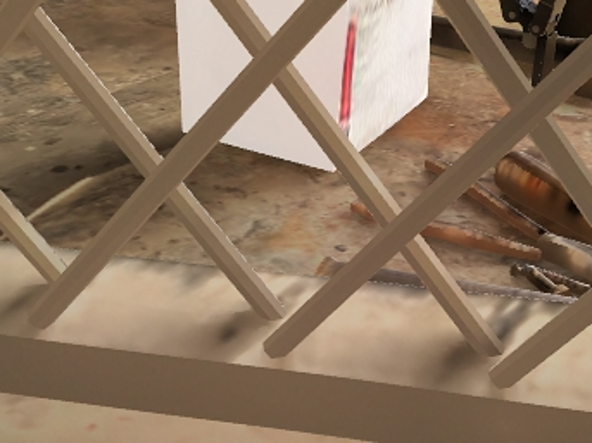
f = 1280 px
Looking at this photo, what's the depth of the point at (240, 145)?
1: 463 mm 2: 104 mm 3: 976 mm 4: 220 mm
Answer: 3
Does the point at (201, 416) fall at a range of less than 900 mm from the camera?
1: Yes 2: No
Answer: 1
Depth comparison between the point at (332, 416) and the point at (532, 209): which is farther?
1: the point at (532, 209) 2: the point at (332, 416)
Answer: 1
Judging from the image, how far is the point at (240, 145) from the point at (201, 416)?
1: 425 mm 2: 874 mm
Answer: 1
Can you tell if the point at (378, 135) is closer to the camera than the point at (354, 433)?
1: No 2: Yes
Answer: 1
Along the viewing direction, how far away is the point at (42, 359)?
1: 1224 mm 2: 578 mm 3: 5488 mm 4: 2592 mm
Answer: 2
